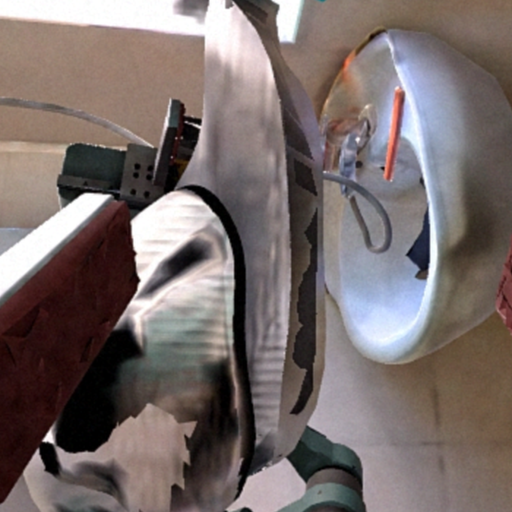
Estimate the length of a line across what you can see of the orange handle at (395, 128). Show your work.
Actual span ≈ 12.7 cm
Edges: (389, 181), (401, 87)
Span in pixels = √((401 - 389)² + (181 - 87)²) = 95 px
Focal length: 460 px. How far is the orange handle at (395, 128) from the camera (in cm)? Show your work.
Depth = focal length · actual span / span in pixels = 460 · 12.7 / 95 = 61.5 cm
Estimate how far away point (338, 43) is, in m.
0.624
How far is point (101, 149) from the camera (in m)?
0.303
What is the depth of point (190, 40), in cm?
61.8
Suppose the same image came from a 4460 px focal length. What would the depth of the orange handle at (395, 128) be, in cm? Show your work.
Depth = focal length · actual span / span in pixels = 4460 · 12.7 / 95 = 596.2 cm
